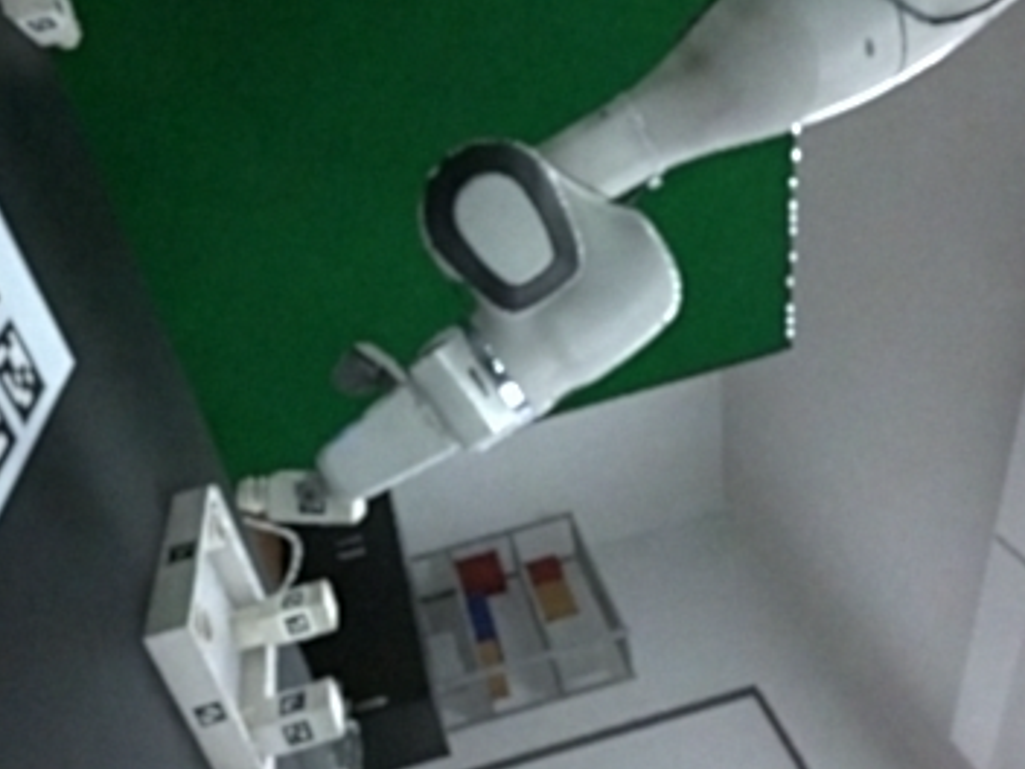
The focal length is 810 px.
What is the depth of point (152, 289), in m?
1.042
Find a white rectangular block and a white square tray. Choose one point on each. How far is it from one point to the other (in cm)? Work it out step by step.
White rectangular block: pixel (298, 720), depth ≈ 60.0 cm
White square tray: pixel (187, 645), depth ≈ 53.7 cm
Difference across the image ≈ 10.0 cm
Depth difference = 60.0 − 53.7 = 6.3 cm
Distance = √(difference across the image² + depth difference²) = √(10.0² + 6.3²) = 11.8 cm
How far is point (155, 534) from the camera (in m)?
0.608
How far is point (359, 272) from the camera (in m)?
1.071
